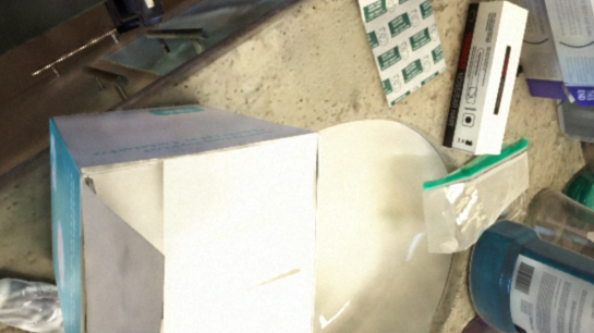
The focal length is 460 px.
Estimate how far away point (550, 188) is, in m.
0.624
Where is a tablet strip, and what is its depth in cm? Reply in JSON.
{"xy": [408, 3], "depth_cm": 43.8}
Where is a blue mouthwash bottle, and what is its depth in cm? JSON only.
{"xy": [572, 290], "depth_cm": 45.1}
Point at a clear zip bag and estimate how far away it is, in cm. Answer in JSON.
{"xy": [458, 220], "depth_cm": 52.5}
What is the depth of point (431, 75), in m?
0.468
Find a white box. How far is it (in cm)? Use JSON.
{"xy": [226, 259], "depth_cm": 19.4}
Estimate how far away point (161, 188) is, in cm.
17.8
